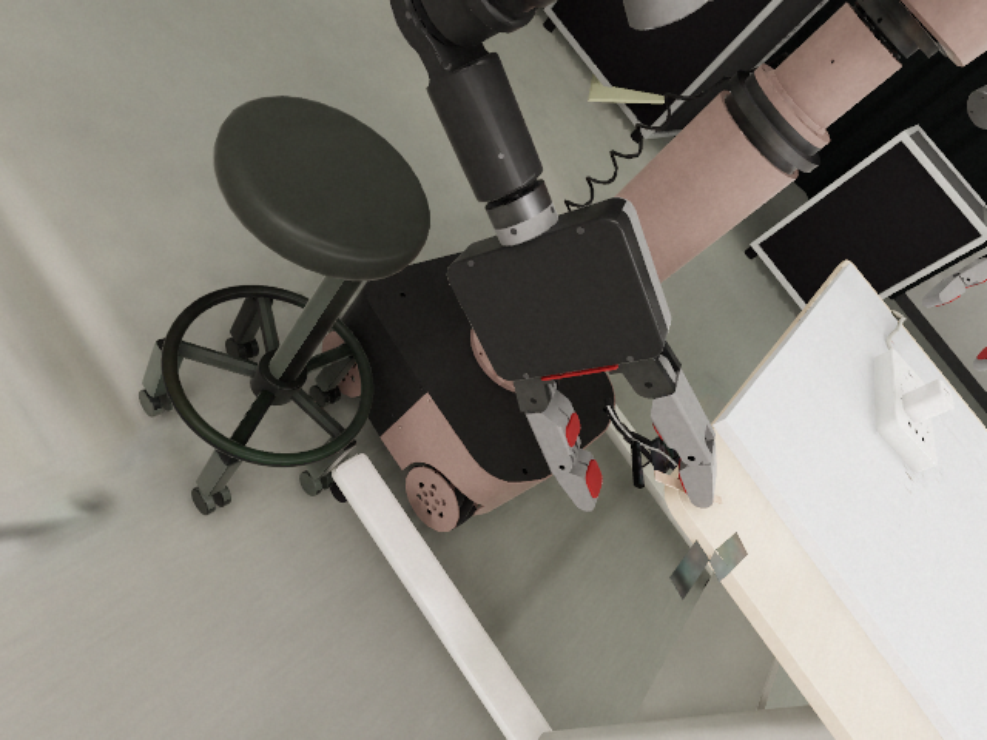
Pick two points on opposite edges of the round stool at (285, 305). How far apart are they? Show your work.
Physical span ≈ 64.1 cm
Opposite edges: (224, 507), (344, 112)
Span in the image = √((344 - 224)² + (507 - 112)²) = 413 px
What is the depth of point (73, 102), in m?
1.21
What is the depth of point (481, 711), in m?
1.06
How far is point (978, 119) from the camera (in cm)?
107.8
